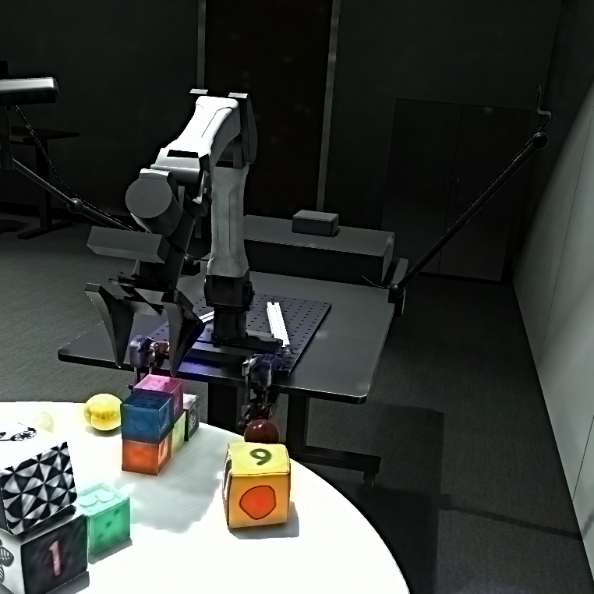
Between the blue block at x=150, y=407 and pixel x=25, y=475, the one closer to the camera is pixel x=25, y=475.
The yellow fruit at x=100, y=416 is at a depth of 108 centimetres.
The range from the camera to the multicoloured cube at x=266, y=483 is 86 centimetres.
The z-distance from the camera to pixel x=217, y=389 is 140 centimetres.
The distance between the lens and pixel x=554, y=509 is 225 centimetres.
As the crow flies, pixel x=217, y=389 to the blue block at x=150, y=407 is 45 centimetres.
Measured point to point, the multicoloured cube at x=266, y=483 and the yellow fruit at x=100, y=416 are 34 centimetres apart.
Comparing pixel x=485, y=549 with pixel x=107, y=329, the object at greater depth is pixel x=485, y=549.
